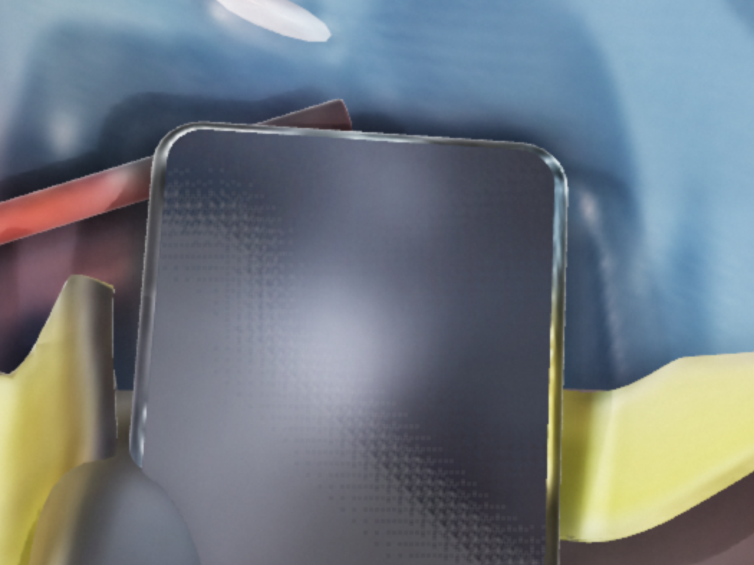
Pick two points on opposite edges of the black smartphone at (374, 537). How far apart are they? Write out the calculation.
Actual size: about 5.7 cm
Endpoints: (189, 533), (558, 542)
Apparent size = sqrt((558 - 189)^2 + (542 - 533)^2) = 369 px
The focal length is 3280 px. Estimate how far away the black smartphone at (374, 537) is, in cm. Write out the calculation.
Distance from the camera = focal length * actual size / apparent size = 3280 * 5.7 / 369 = 50.7 cm
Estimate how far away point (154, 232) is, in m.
0.525
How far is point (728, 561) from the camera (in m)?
0.519
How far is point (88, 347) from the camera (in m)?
0.512
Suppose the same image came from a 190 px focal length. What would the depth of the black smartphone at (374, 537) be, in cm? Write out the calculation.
Distance from the camera = focal length * actual size / apparent size = 190 * 5.7 / 369 = 2.9 cm
